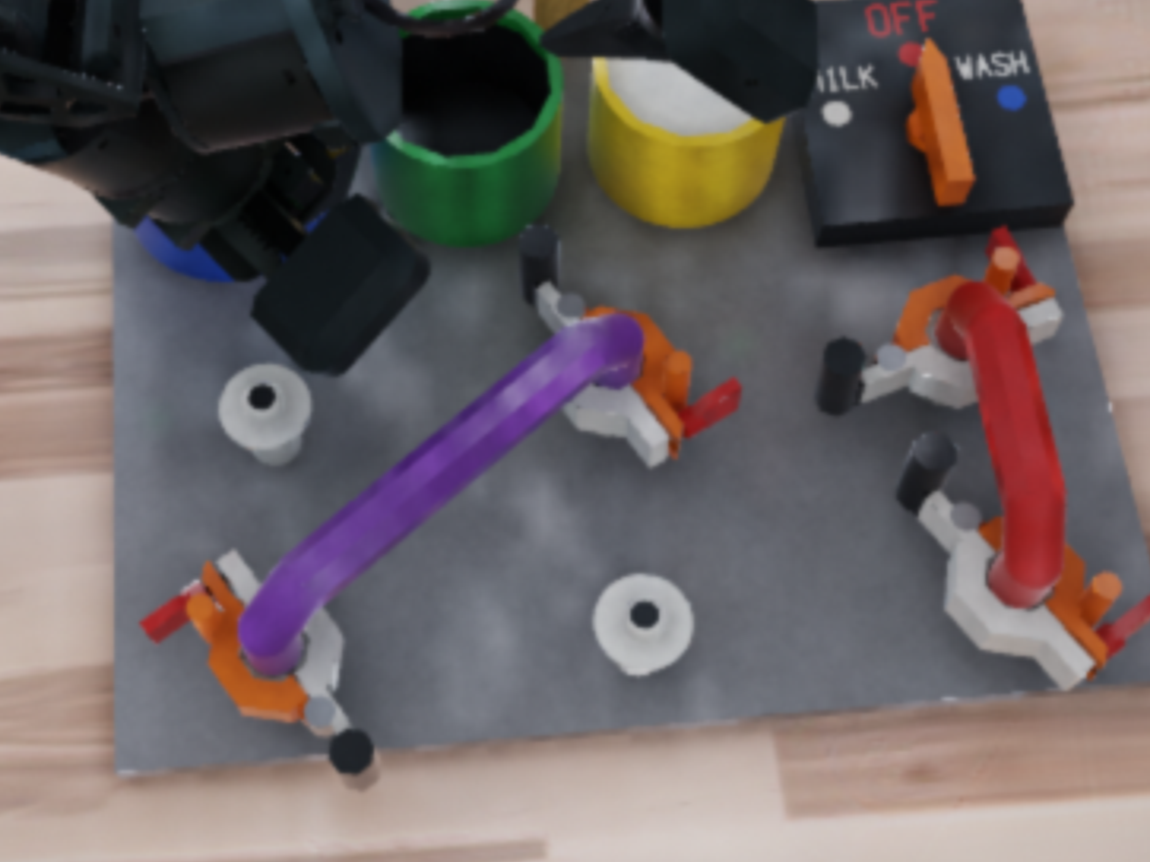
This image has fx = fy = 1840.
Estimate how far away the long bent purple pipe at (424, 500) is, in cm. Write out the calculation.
Actual size ≈ 20.6 cm
Edges: (245, 665), (627, 315)
Size in the image = √((627 − 245)² + (665 − 315)²) = 518 px
Depth = focal length × actual size / size in the image = 1840 × 20.6 / 518 = 73.2 cm
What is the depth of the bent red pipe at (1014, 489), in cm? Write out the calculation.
Actual size ≈ 13.3 cm
Edges: (965, 282), (1042, 604)
Size in the image = √((1042 − 965)² + (604 − 282)²) = 331 px
Depth = focal length × actual size / size in the image = 1840 × 13.3 / 331 = 73.9 cm
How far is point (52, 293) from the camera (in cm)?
88.6
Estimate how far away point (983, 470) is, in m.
0.81
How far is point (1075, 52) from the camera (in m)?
0.92
